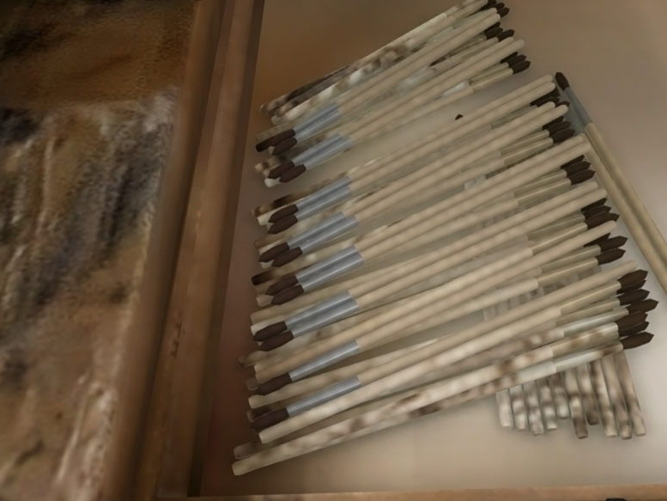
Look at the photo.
**Which is the more faraway one, point [288, 477] or point [468, 168]? Answer in a sentence.**
Point [468, 168], it's more distant.

**Of point [110, 395] and the small paintbrush located at [382, 112], which sits deeper in the scene? Answer in a sentence.**
The small paintbrush located at [382, 112] is the farther one.

**Check whether the distance from the camera to point [637, 75] exceeds 20 centimetres.**
yep

**Check: point [304, 308] nearer than 60 centimetres to camera?**
yep

**Report the depth value at point [497, 474]. [cm] Answer in a sentence.**
The camera is 27.4 centimetres from point [497, 474].

